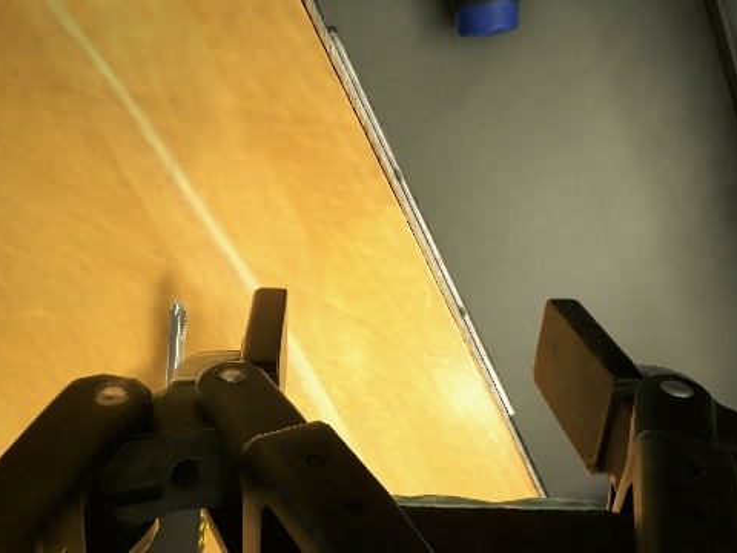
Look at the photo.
Give the depth of the spot at <527, 74> relative to the camera. Round it. Spell it out.
forty-one centimetres
Please determine how far apart the spot at <527, 74> and the spot at <653, 223> are. Round it. Spell it out.
thirteen centimetres
Compute the depth of the spot at <653, 223> in camera coordinates. Round it. Spell it out.
forty-five centimetres
Need the farther of the spot at <376, 286> and the spot at <670, 407> from the camera.
the spot at <376, 286>
Along the viewing direction, how far away is the spot at <680, 470>? Round it. Spell it out.
nine centimetres
Depth of the spot at <479, 195> from the viewer? Round it. Spell it out.
forty-four centimetres
distance from camera to the spot at <306, 112>? Round it. Spell it out.
twenty-one centimetres
